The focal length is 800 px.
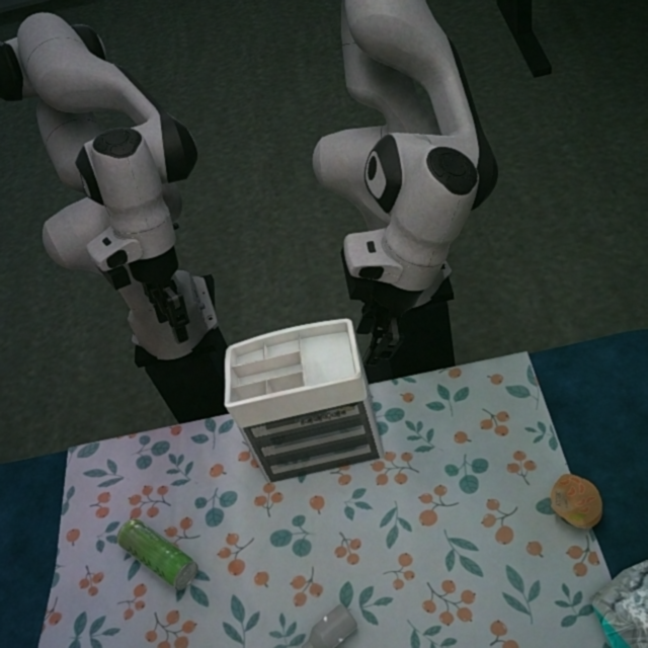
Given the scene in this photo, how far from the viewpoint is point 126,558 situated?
140.8 cm

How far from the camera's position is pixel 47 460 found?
62.03 inches

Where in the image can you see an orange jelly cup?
(574,496)

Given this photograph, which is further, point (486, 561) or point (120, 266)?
point (486, 561)

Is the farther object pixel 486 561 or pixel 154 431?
pixel 154 431

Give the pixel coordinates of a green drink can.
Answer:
(145, 543)

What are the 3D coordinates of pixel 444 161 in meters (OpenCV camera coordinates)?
(0.146, -0.197, 0.971)

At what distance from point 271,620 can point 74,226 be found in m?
0.738

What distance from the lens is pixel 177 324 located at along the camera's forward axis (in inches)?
49.27

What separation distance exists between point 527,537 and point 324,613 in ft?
1.137

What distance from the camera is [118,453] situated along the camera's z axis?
5.091 ft

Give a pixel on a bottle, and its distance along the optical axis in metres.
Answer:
(342, 620), 1.223 metres

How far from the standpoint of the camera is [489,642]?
120.3 cm

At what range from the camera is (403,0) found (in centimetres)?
107.4

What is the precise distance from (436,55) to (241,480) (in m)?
0.806

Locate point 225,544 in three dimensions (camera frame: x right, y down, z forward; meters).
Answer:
(-0.171, 0.381, 1.388)

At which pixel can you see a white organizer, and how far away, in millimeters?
(322, 424), 1325 millimeters

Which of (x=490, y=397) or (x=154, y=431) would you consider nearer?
(x=490, y=397)

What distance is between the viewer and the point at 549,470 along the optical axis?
4.446 feet

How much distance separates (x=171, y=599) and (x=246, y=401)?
0.378 meters

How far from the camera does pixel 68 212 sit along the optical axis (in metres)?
1.399
